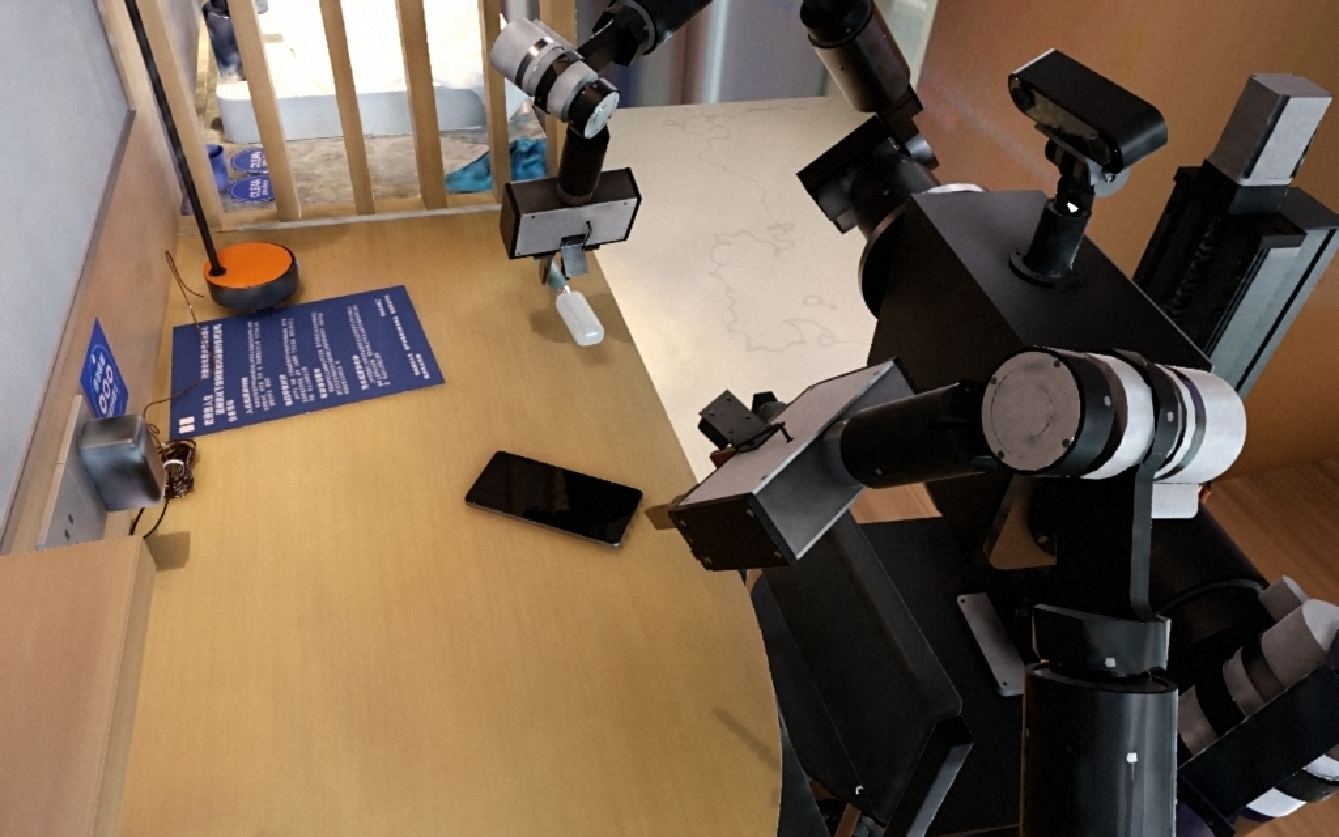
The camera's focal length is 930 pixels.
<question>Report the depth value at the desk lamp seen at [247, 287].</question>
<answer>108.9 centimetres.</answer>
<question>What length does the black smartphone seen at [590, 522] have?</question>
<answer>16.1 centimetres.</answer>
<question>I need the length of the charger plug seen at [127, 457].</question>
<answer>8.2 centimetres.</answer>
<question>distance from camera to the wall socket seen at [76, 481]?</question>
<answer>73.3 centimetres.</answer>
